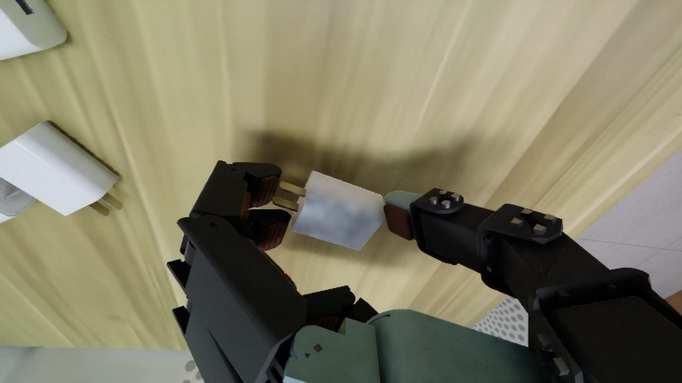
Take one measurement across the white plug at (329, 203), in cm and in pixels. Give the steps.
Actual size ≈ 3.7 cm
Opposite edges: (317, 238), (338, 180)
Size in pixels = √((338 - 317)² + (238 - 180)²) = 62 px
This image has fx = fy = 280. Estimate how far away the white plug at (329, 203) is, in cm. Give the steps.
Distance = focal length × actual size / size in pixels = 280 × 3.7 / 62 = 16.7 cm
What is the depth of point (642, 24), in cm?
13.8
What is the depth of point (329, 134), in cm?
17.2
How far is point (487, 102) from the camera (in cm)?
16.2
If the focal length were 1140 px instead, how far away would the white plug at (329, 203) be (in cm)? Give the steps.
Distance = focal length × actual size / size in pixels = 1140 × 3.7 / 62 = 68.0 cm
